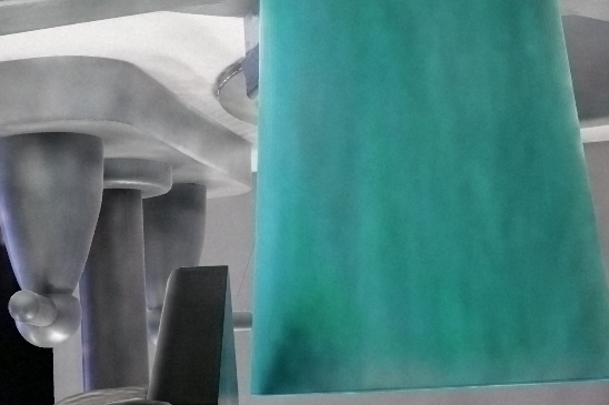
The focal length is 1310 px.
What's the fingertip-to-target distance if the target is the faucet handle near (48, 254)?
approx. 6.9 inches
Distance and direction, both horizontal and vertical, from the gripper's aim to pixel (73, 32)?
2.9 inches left, then 0.1 inches up
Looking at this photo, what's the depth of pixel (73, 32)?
approx. 11.5 inches
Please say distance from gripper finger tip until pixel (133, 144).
approx. 7.5 inches
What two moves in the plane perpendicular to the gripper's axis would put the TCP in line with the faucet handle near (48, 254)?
3.3 inches left, then 2.2 inches down
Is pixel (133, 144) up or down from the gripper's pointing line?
down
